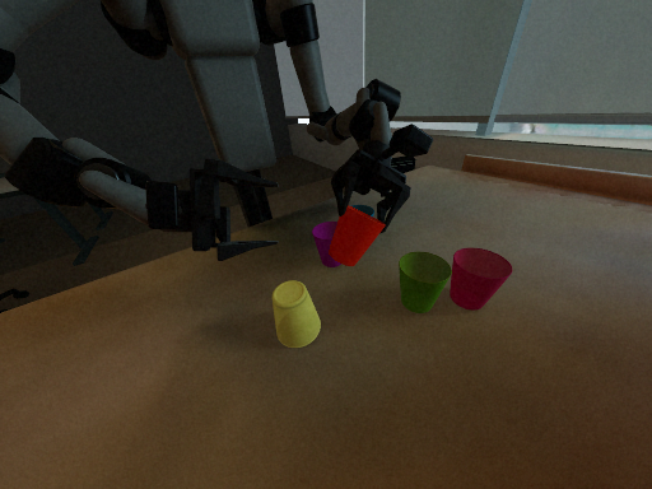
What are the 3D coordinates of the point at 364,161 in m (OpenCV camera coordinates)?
(0.063, -0.135, 0.339)

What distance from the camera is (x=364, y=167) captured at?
353 millimetres

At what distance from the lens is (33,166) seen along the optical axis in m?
0.22

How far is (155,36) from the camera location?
46.5 centimetres

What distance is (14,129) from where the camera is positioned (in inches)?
9.47

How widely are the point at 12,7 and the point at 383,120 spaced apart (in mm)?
572

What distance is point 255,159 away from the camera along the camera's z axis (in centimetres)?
65.7

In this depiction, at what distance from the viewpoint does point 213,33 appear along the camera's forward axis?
1.536 feet

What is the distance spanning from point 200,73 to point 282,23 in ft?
0.76

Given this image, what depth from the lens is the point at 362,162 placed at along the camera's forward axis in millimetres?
343

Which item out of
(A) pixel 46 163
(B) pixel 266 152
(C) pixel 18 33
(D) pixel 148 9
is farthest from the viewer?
(B) pixel 266 152

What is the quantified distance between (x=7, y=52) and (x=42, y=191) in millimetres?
301

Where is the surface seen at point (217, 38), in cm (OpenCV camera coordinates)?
(-24.8, -46.8, 47.6)

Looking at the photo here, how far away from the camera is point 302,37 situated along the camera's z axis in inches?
19.95

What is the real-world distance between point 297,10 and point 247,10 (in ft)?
0.38

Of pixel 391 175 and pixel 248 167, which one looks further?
pixel 248 167

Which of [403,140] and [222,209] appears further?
[222,209]
